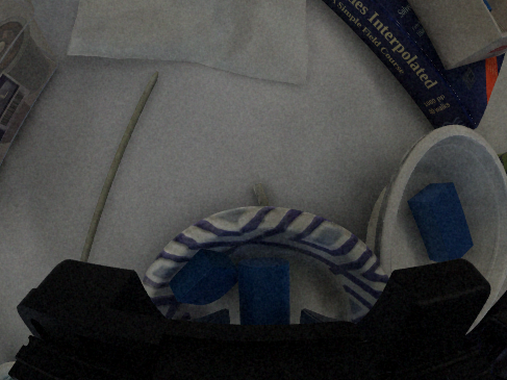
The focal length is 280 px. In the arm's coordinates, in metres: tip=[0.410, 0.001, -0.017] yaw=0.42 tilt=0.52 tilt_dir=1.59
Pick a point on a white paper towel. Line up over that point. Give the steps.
White paper towel: at (206, 27)
Spot straight below the gripper: (258, 303)
Offset right in the picture ≈ -0.036 m
Offset up in the picture ≈ 0.186 m
Picture right, in the arm's axes = (cos(yaw), sin(yaw)) = (cos(0.42), sin(0.42)) = (0.913, 0.408)
Picture up, in the arm's axes = (-sin(yaw), cos(yaw)) = (-0.408, 0.913)
Move = offset right × picture right + offset up × picture up = -0.036 × (0.913, 0.408) + 0.186 × (-0.408, 0.913) = (-0.109, 0.155) m
New position = tip + move = (0.410, 0.001) + (-0.109, 0.155) = (0.301, 0.156) m
Length of the move = √((-0.109)² + 0.155²) = 0.189 m
Lined up already (within 0.02 m)? 0.189 ≥ 0.02, so no
